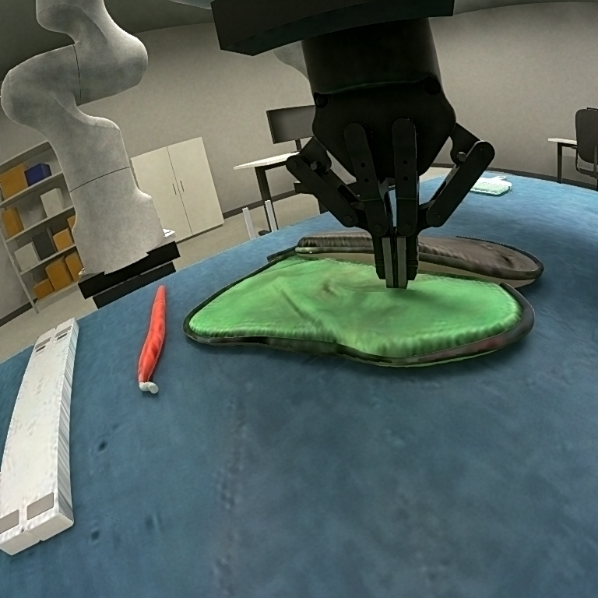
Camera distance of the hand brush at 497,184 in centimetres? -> 47.1 cm
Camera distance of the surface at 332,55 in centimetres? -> 11.2 cm
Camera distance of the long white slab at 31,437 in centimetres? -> 13.4 cm
